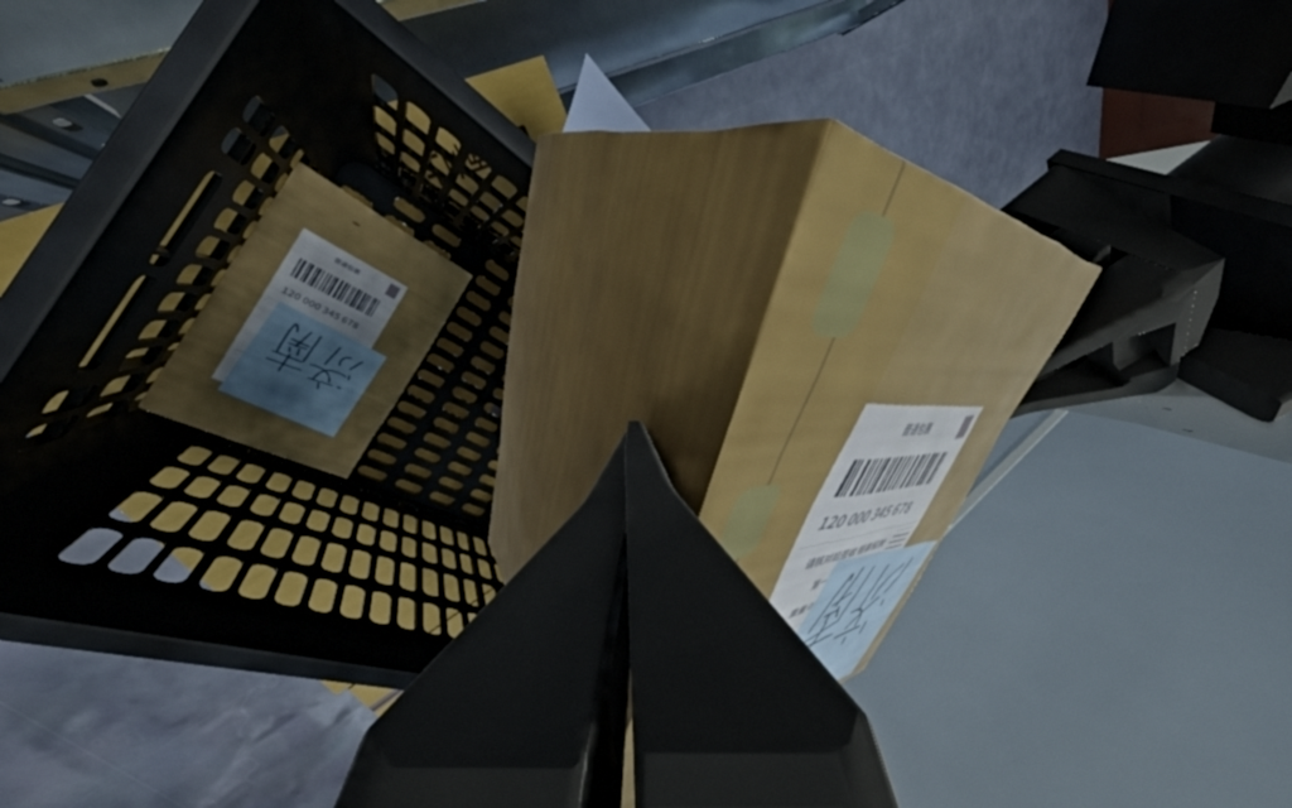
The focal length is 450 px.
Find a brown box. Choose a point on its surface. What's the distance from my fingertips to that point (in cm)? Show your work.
Where the fingertips would meet: pixel (633, 445), depth ≈ 10.9 cm
Brown box: pixel (313, 355), depth ≈ 34.1 cm
Ahead = object depth - fingertip depth = 34.1 - 10.9 = 23.2 cm
Right of the fingertips ≈ -25.2 cm
Down from the fingertips ≈ -4.7 cm
Total distance = sqrt(ahead^2 + right^2 + down^2) = sqrt(23.2^2 + (-25.2)^2 + (-4.7)^2) = 34.6 cm
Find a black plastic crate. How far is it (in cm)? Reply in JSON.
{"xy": [131, 612], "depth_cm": 22.6}
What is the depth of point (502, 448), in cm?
21.0
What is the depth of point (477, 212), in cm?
48.2
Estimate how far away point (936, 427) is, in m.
0.132
